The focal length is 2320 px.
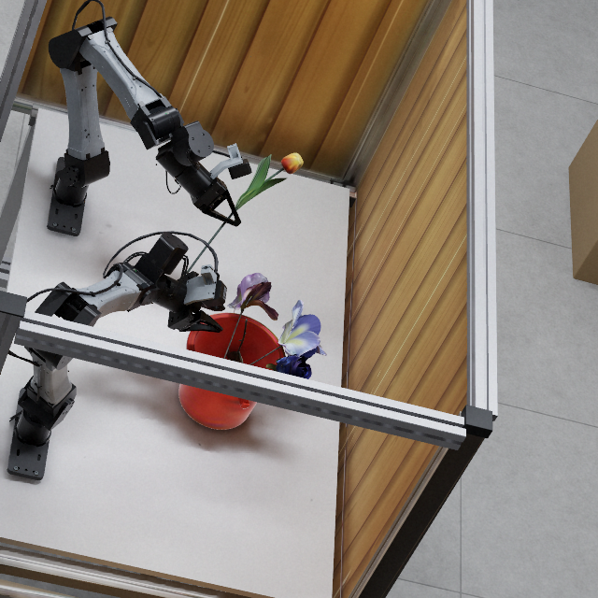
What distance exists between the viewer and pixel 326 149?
508.5 centimetres

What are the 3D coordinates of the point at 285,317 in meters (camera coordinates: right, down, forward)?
(-0.028, 0.037, 4.784)

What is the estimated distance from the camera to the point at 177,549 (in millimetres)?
4334

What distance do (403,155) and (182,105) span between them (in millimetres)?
539

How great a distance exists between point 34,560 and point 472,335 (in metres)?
0.935

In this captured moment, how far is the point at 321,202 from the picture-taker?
5026 mm

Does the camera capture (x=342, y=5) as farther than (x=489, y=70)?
Yes

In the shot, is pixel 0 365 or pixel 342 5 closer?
pixel 0 365

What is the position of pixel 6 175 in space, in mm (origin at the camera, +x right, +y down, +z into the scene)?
(-734, -310, 5825)

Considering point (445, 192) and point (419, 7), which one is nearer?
point (445, 192)

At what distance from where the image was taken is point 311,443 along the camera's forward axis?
4.596 meters

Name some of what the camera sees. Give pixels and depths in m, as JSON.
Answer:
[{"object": "blue purple iris", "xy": [304, 330], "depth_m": 4.503}, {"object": "orange tulip", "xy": [257, 184], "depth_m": 4.505}]

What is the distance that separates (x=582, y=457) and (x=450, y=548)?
1.682ft

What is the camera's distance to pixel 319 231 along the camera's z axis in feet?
16.302

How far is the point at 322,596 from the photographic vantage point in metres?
4.372

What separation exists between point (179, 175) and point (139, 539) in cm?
70.3

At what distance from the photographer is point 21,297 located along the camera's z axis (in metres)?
3.651

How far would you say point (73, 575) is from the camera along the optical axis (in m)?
4.257
